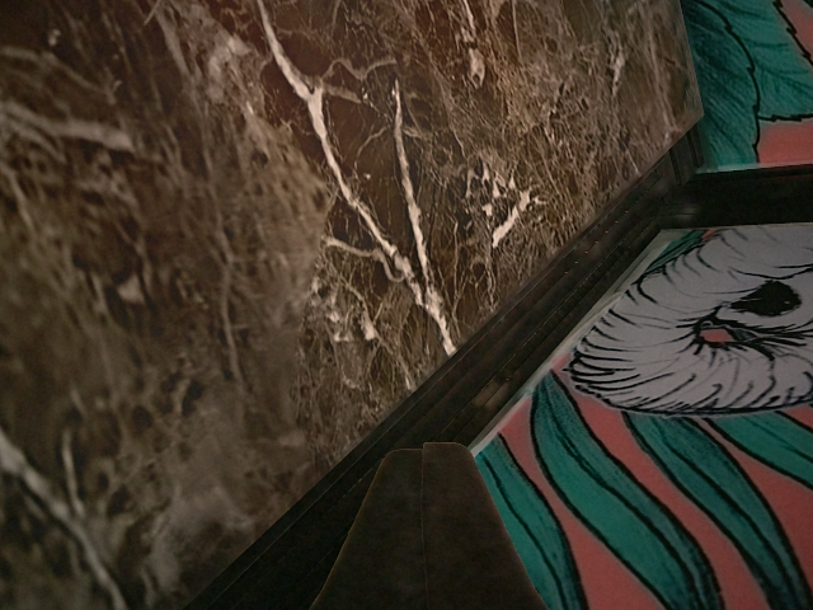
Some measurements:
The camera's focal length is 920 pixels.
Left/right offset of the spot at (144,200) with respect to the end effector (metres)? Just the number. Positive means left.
+0.082

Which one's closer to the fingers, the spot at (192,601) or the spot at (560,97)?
spot at (192,601)

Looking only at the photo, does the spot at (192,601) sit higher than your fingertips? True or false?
False

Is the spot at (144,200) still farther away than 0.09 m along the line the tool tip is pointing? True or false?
True

